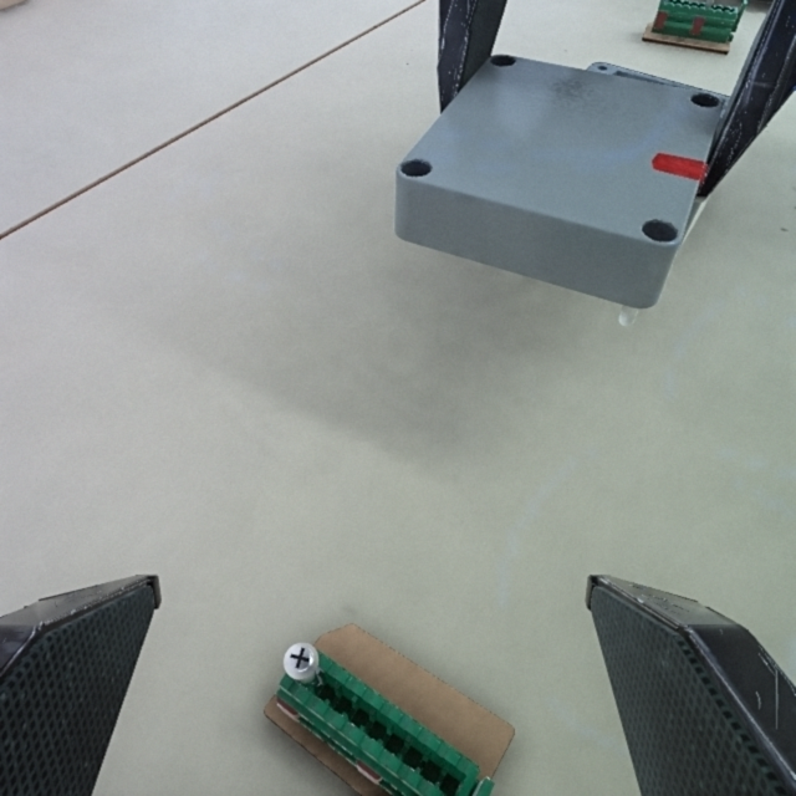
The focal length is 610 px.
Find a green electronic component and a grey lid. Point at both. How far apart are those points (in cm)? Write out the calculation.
Green electronic component: at (688, 25), depth ~ 38.2 cm
Grey lid: at (484, 174), depth ~ 15.9 cm
Offset in the image plane ~ 23.6 cm
Depth offset = 38.2 - 15.9 = 22.3 cm
Total distance = sqrt(offset in the image plane**2 + depth offset**2) = sqrt(23.6**2 + 22.3**2) = 32.5 cm
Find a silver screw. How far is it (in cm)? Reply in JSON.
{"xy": [305, 658], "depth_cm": 12.9}
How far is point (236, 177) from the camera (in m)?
0.296
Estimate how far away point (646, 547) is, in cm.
18.2
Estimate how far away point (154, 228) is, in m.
0.271
